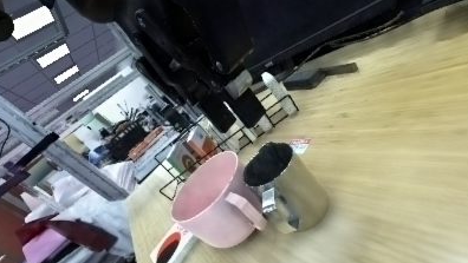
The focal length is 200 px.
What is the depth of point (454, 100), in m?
0.235
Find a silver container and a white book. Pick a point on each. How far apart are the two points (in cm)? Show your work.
Silver container: pixel (280, 201), depth ≈ 20.9 cm
White book: pixel (174, 238), depth ≈ 37.0 cm
Gap in the image plane ≈ 20.0 cm
Depth gap = 37.0 - 20.9 = 16.1 cm
Straight-line distance = sqrt(gap in the image plane^2 + depth gap^2) = sqrt(20.0^2 + 16.1^2) = 25.7 cm
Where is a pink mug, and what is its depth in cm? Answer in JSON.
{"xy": [219, 202], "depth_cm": 23.1}
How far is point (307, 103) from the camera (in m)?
0.464
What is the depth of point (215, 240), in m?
0.256
